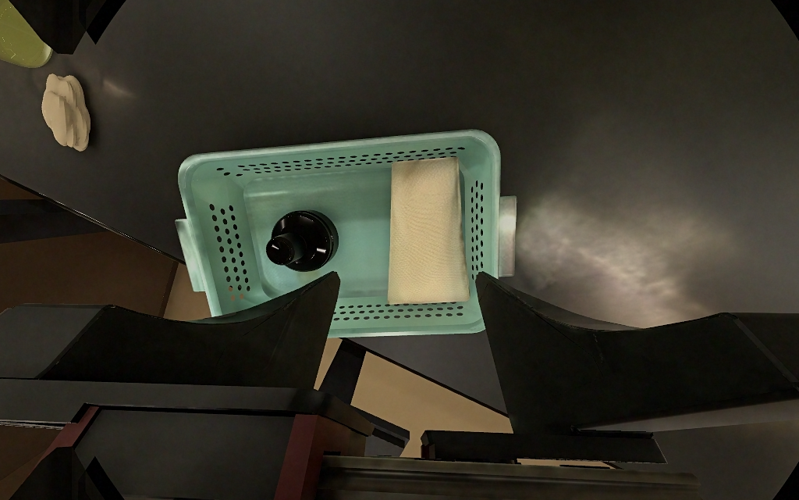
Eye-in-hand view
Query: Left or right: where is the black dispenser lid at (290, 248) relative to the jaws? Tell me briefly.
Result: From what I can see, left.
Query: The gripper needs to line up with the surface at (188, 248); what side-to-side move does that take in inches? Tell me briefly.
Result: Around 7.9 inches left.
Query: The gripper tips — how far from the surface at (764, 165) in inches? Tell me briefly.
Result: Approximately 14.8 inches.
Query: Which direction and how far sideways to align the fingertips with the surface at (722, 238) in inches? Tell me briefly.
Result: Estimate: 13.0 inches right.
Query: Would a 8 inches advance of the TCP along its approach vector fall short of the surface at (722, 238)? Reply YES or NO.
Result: NO
